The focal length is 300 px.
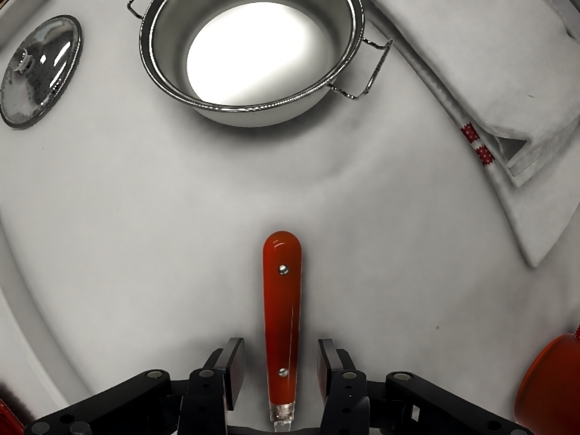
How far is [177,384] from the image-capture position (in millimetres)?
93

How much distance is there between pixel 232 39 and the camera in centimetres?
14.1

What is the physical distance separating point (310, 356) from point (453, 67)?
6.54 inches

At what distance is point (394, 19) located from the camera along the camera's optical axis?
0.125 meters

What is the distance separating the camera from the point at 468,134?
0.136 metres

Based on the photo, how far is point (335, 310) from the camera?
5.47 inches

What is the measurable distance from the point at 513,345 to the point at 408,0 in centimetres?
21.2

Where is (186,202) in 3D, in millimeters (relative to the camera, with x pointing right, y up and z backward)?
(-51, 7, -140)

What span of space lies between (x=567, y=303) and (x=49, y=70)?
1.275 ft

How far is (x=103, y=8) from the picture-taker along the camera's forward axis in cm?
14.4

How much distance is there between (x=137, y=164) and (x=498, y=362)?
24.1 cm

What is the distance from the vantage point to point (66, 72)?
13.9 cm

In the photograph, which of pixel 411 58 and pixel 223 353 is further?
pixel 411 58

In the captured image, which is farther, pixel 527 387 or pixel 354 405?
pixel 527 387

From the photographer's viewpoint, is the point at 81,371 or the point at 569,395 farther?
the point at 81,371

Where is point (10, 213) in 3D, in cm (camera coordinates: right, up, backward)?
(-19.6, 0.3, -14.3)

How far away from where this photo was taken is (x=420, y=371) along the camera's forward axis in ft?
0.453
